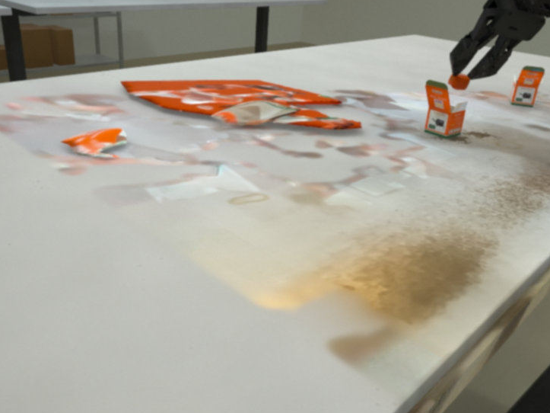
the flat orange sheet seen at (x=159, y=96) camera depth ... 108.2 centimeters
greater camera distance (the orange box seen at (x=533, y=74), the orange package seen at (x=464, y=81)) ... the orange box
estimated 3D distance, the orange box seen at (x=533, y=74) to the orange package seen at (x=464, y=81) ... 32.2 centimeters
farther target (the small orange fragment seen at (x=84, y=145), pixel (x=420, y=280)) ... the small orange fragment seen at (x=84, y=145)
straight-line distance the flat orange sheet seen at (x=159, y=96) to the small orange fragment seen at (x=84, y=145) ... 30.3 centimeters
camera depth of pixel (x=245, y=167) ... 80.3 centimeters
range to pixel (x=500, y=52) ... 93.1 centimeters
